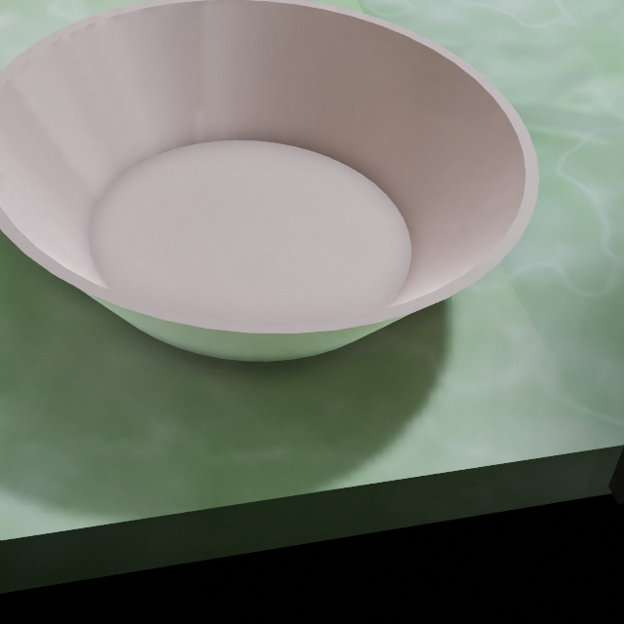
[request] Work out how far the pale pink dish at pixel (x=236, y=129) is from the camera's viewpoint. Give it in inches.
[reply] 13.2 inches
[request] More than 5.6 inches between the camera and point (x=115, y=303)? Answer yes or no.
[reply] yes
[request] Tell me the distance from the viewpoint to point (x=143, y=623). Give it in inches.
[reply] 10.8 inches
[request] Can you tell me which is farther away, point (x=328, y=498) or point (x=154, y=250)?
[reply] point (x=154, y=250)
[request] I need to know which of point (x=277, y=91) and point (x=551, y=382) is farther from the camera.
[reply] point (x=277, y=91)
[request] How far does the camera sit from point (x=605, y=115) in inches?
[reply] 14.4 inches
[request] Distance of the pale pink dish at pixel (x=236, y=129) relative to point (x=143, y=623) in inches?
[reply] 5.2 inches
